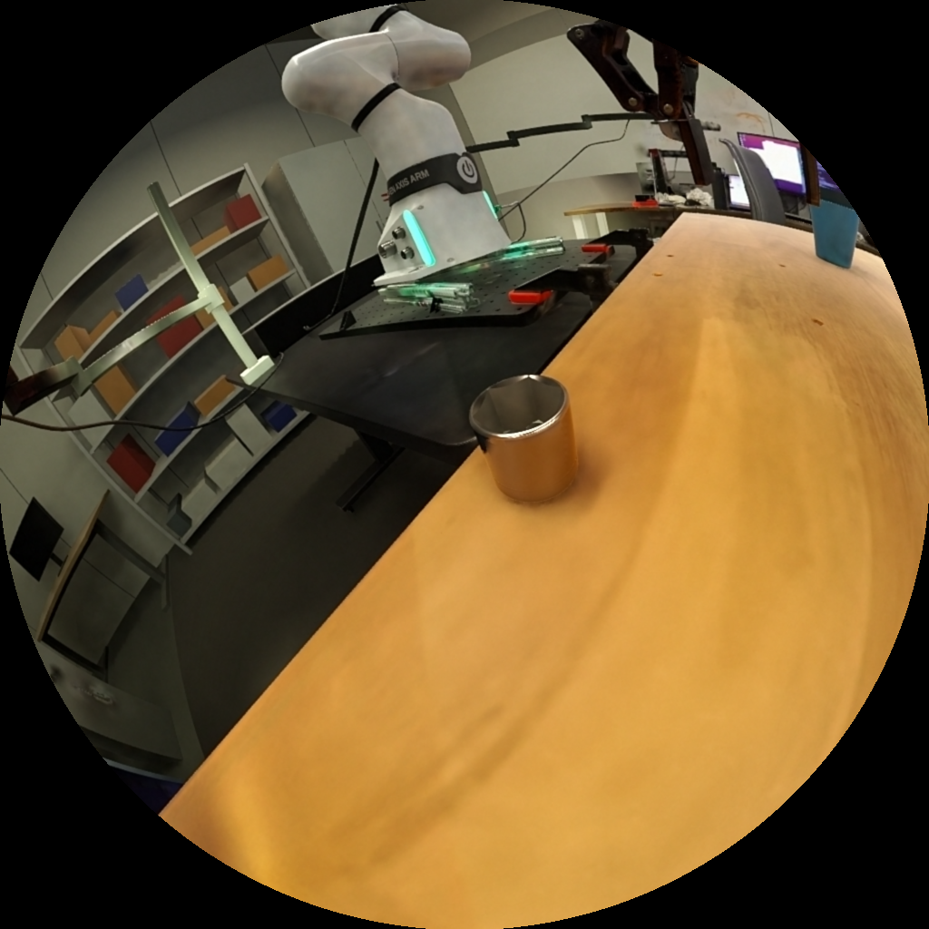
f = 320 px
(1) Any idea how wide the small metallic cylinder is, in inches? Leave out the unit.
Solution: 1.0
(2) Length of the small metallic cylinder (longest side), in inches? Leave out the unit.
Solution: 1.4
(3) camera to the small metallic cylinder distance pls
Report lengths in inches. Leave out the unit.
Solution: 2.9
